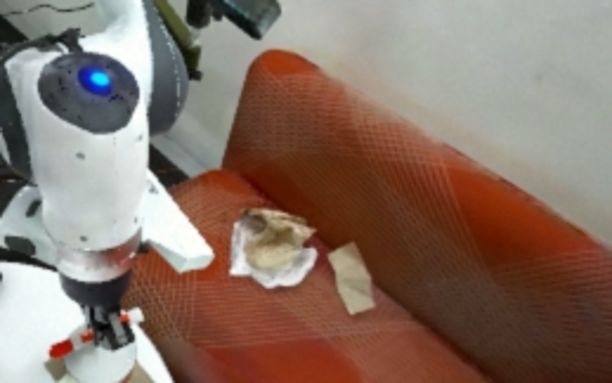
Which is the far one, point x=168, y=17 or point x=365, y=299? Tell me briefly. Point x=365, y=299.
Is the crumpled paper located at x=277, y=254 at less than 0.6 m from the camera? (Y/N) N
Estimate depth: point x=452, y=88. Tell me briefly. 1.285 m, roughly.
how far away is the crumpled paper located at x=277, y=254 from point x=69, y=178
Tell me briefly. ~0.922 m
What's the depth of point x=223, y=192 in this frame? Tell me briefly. Maybe 1.349 m.
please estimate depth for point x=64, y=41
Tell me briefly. The depth is 0.376 m.
